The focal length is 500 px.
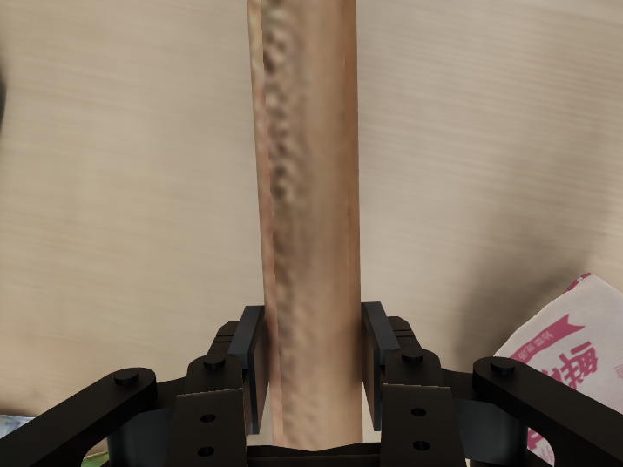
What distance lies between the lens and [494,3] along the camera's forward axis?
0.260 metres

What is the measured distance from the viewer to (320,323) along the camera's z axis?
13.5 centimetres

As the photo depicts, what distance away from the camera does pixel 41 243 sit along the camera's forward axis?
28.5 centimetres

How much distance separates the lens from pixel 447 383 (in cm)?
11.2

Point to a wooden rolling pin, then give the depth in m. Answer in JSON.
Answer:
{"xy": [315, 417], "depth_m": 0.140}

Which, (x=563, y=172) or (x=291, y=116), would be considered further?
(x=563, y=172)

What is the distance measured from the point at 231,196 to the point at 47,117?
10.7cm

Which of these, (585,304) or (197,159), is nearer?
(585,304)

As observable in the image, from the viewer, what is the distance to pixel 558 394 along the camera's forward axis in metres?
0.097

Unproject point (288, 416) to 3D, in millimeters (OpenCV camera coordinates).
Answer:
(-6, 52, 143)

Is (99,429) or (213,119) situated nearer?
(99,429)

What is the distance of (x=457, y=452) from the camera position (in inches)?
2.88

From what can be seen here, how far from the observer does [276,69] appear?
123 mm

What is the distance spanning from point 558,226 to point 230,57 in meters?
0.203

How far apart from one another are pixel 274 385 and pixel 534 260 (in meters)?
0.201

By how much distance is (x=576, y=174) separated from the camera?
279mm

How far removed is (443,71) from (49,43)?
0.207m

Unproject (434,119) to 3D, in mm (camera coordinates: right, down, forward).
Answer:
(66, -61, 272)
